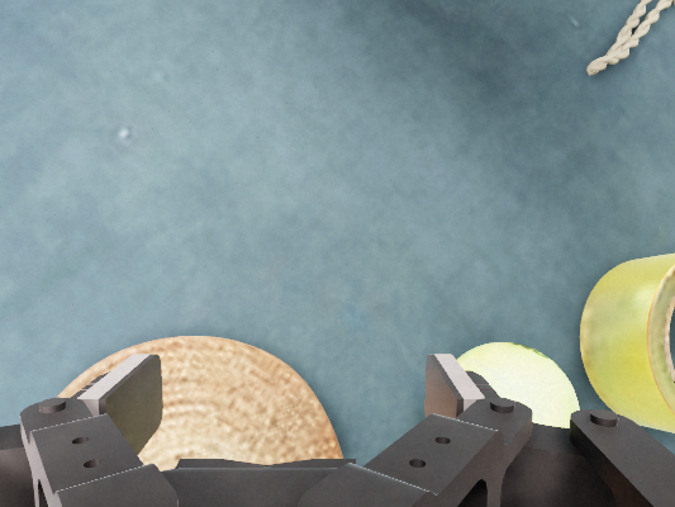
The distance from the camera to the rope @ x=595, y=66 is 32.7 centimeters.
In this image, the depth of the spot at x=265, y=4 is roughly 28.7 centimeters.
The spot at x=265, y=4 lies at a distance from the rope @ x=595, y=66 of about 20.4 centimeters.
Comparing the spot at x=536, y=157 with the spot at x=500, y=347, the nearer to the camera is the spot at x=500, y=347.
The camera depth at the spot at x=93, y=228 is 25.0 centimeters.
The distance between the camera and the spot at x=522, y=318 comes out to 29.8 centimeters.
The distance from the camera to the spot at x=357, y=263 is 27.9 centimeters.
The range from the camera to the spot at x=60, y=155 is 25.1 centimeters.
